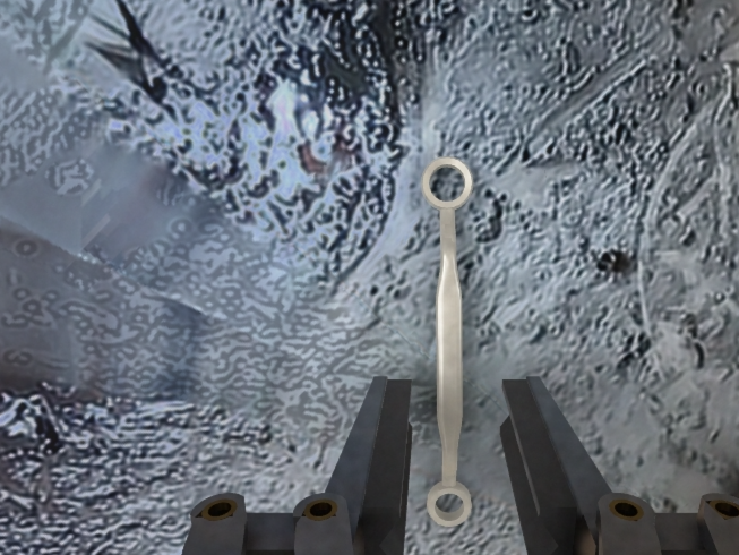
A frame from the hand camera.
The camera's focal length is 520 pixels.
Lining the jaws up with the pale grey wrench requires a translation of 4 mm left and 20 mm up.
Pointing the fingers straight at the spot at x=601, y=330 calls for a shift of 52 mm right and 17 mm up.
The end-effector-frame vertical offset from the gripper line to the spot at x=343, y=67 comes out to 102 mm up.
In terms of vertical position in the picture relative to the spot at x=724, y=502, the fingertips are further up.
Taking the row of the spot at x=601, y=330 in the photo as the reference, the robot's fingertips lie below it.
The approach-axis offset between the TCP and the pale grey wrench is 8 mm.
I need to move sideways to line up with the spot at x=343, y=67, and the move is 36 mm left.
